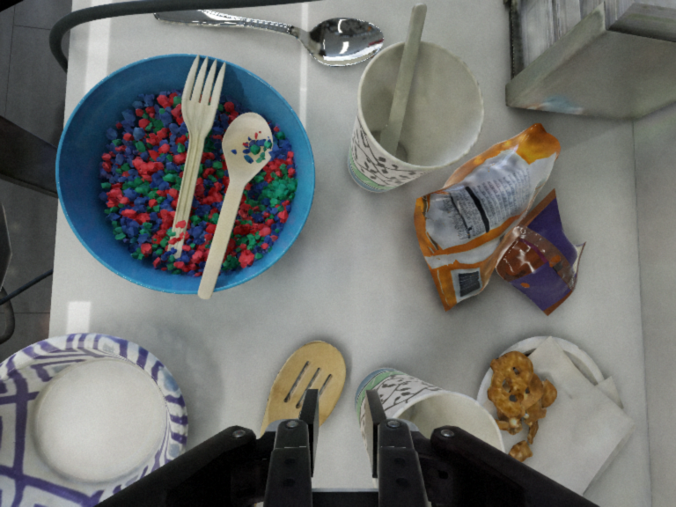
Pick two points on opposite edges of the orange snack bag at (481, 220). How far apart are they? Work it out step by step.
Physical size ~ 13.9 cm
Edges: (426, 262), (552, 167)
Size in the image = sqrt((552 - 426)**2 + (262 - 167)**2) = 158 px
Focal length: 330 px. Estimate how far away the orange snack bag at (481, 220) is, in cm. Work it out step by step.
Distance from the camera = focal length * physical size / size in the image = 330 * 13.9 / 158 = 29.0 cm
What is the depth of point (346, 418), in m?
0.309
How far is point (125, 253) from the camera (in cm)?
24.4
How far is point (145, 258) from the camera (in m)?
0.253
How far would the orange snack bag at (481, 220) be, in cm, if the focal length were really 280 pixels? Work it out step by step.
Distance from the camera = focal length * physical size / size in the image = 280 * 13.9 / 158 = 24.6 cm
